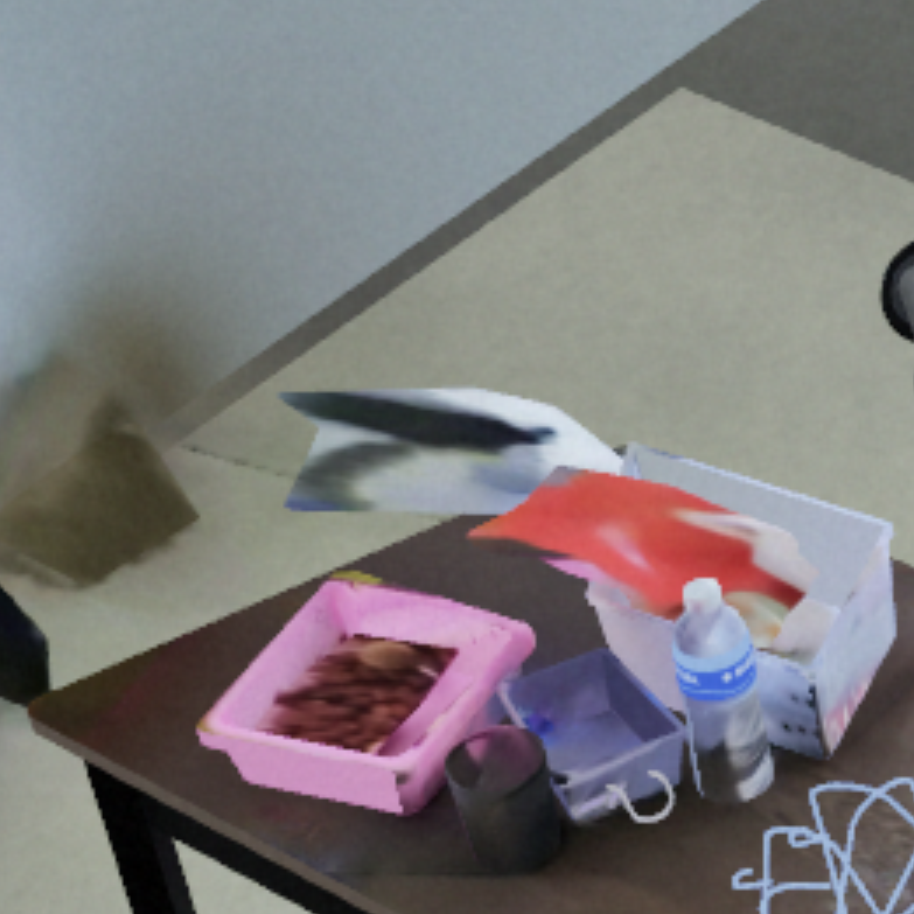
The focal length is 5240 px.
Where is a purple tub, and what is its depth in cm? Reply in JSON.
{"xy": [586, 723], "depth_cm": 464.5}
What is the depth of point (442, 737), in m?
4.56
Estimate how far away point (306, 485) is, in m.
4.95
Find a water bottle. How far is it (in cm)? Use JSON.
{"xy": [730, 719], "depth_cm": 447.7}
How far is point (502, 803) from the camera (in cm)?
445.6
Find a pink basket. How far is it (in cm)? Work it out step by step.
Location: (362, 660)
Edges: (286, 791), (458, 602)
Apparent size = sqrt((458 - 286)**2 + (791 - 602)**2) = 256 px
True size ~ 23.1 cm
Distance = focal length * true size / apparent size = 5240 * 23.1 / 256 = 472.8 cm
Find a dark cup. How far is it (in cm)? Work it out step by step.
Location: (520, 803)
Edges: (488, 728), (517, 871)
Apparent size = sqrt((517 - 488)**2 + (871 - 728)**2) = 146 px
True size ~ 12.6 cm
Distance = focal length * true size / apparent size = 5240 * 12.6 / 146 = 452.2 cm
